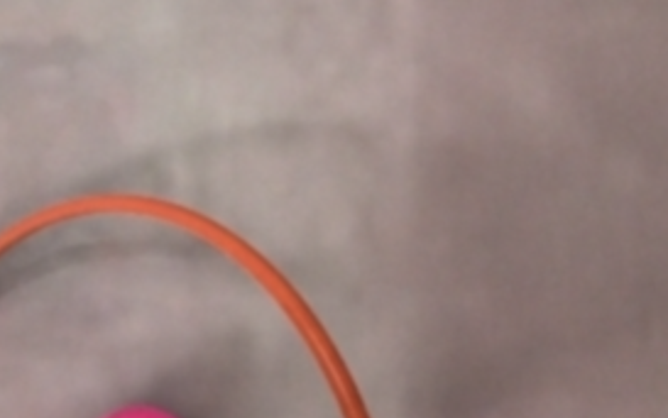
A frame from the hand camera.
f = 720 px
Operator: Let me know the depth of the spot at (77,213). [centimetres]
Robot: 16.0 centimetres
Operator: How far away from the viewer does the orange ring at (341,387) sit (centimetres)?
Robot: 12.2 centimetres
Operator: how far is the spot at (77,213) from the orange ring at (341,387) in real life
[centimetres]
Robot: 7.4 centimetres
Operator: Estimate how far from the lens the spot at (324,343) is. [centimetres]
Robot: 12.5 centimetres
Operator: What distance separates the spot at (338,363) from the camera (centimetres)?
Robot: 12.4 centimetres
Operator: i need the depth for the spot at (331,358)
[centimetres]
Robot: 12.4 centimetres
Operator: Determine the distance from the spot at (338,363) to the spot at (324,343). [centimetres]
Robot: 0.4 centimetres
